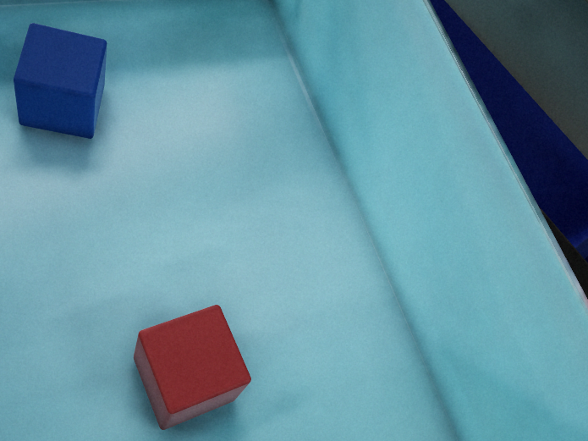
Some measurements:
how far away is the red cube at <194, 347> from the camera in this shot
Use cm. About 25.1 cm.
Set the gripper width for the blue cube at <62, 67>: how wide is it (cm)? About 4.0 cm.
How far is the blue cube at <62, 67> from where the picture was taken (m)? About 0.288 m.
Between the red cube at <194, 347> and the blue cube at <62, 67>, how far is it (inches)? About 5.4 in.
